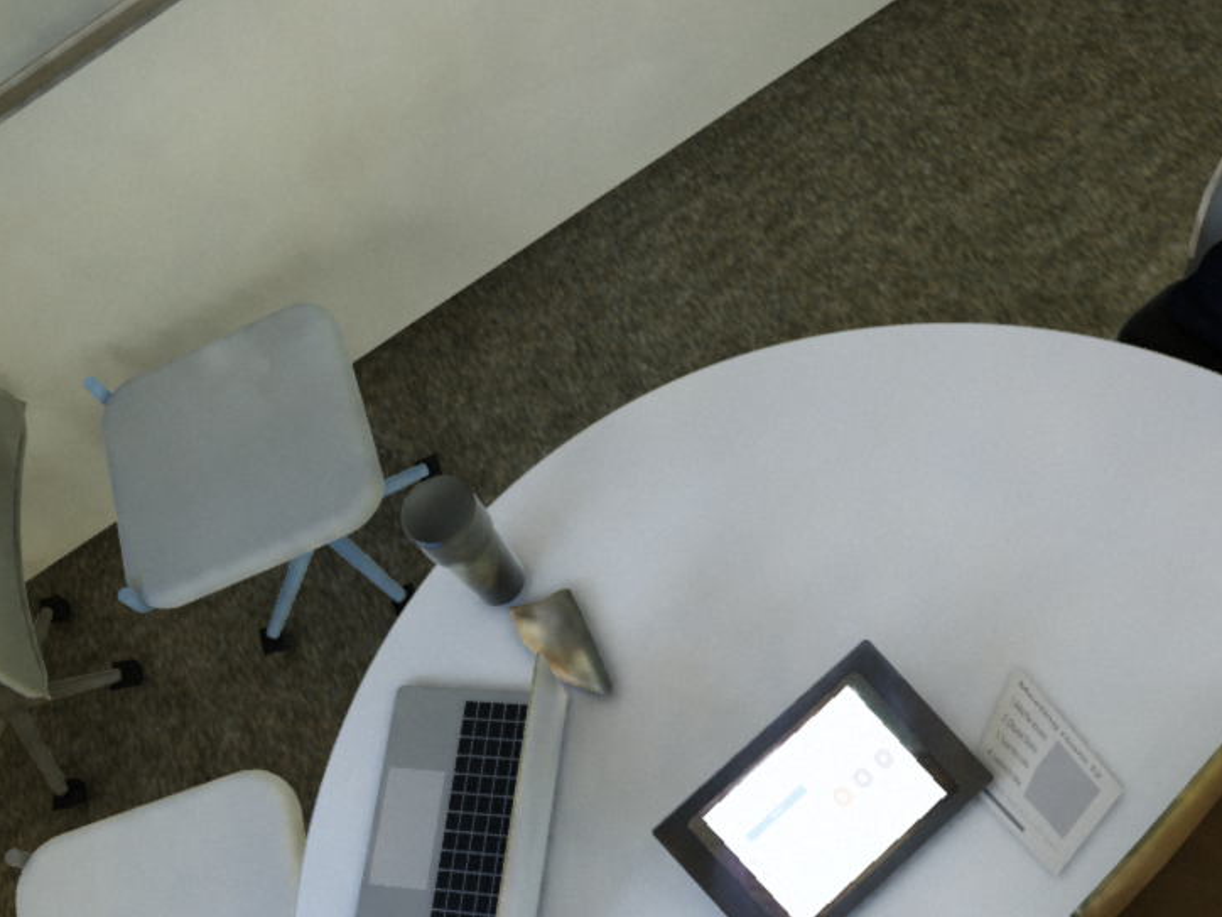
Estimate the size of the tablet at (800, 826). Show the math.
Physical span ≈ 30.1 cm
Endpoints: (715, 904), (931, 707)
Span in pixels = √((931 − 715)² + (904 − 707)²) = 292 px
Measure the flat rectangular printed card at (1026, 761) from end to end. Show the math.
Physical span ≈ 14.6 cm
Endpoints: (990, 723), (1091, 830)
Span in pixels = √((1091 − 990)² + (830 − 723)²) = 147 px
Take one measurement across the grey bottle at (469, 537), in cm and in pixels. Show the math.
Physical span ≈ 7.7 cm
Endpoints: (442, 565), (491, 516)
Span in pixels = √((491 − 442)² + (565 − 516)²) = 69 px
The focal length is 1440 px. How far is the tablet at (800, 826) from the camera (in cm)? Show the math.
Distance from the camera = focal length × physical span / span in pixels = 1440 × 30.1 / 292 = 148.4 cm
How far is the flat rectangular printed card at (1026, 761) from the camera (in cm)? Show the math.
Distance from the camera = focal length × physical span / span in pixels = 1440 × 14.6 / 147 = 143.0 cm
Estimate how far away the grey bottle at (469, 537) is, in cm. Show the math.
Distance from the camera = focal length × physical span / span in pixels = 1440 × 7.7 / 69 = 160.7 cm
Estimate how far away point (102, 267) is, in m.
2.400
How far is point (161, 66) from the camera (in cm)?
217.4
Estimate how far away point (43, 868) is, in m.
2.086
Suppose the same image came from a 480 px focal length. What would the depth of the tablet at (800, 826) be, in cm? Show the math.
Distance from the camera = focal length × physical span / span in pixels = 480 × 30.1 / 292 = 49.5 cm
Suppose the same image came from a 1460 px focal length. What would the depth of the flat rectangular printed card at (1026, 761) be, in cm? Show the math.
Distance from the camera = focal length × physical span / span in pixels = 1460 × 14.6 / 147 = 145.0 cm
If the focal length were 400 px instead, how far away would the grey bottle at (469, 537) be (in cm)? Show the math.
Distance from the camera = focal length × physical span / span in pixels = 400 × 7.7 / 69 = 44.6 cm
